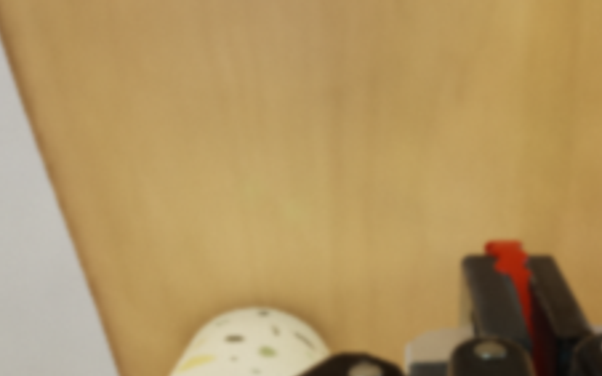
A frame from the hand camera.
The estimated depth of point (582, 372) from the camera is 12 cm.
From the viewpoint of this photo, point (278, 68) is 31 cm away.
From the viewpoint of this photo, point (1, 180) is 32 cm away.
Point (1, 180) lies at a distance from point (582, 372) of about 25 cm.
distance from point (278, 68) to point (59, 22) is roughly 7 cm
